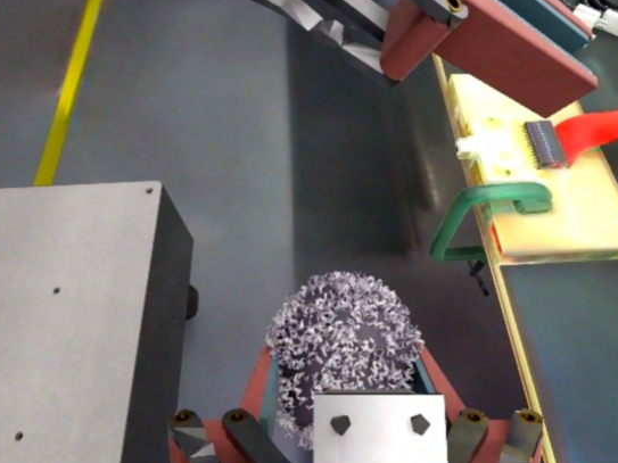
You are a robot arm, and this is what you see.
> Does the red ribbon cable at pixel column 578, row 138 lie farther from the camera than the surface at column 420, row 11?
Yes
> Report the depth value at the surface at column 555, row 75.
14.5 centimeters
> Is the scourer at pixel column 357, row 352 farther from the camera than the surface at column 47, row 428?
No
> How far off is the green clamp at pixel column 537, row 196 from whoever took this picture?
23.0 centimeters
> Can you measure the green clamp at pixel column 537, row 196 to the red ribbon cable at pixel column 578, row 138?
5.9 centimeters
> Quick one: depth of the surface at column 23, row 238?
65.7 centimeters
> in the picture how much farther away the surface at column 601, row 187 is than the surface at column 255, row 462
12.1 centimeters
> what is distance of the surface at column 603, row 313 to the camera
22.0 centimeters
